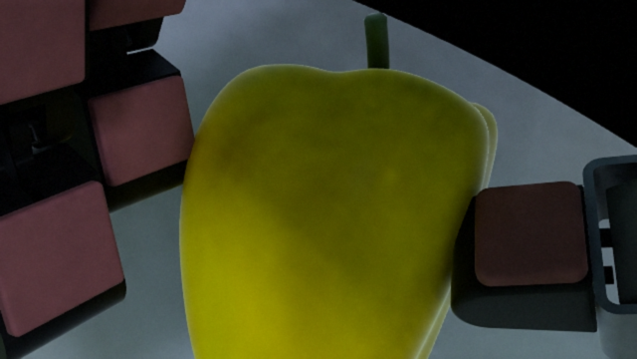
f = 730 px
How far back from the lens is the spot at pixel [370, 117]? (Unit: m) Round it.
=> approximately 0.15 m
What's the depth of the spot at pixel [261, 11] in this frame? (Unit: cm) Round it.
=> approximately 28 cm
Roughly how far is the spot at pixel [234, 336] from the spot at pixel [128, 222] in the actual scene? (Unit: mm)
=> approximately 139 mm
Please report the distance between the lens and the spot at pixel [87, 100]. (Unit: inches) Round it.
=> approximately 6 in
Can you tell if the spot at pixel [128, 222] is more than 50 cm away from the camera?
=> no
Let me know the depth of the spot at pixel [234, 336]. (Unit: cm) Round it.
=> approximately 15 cm
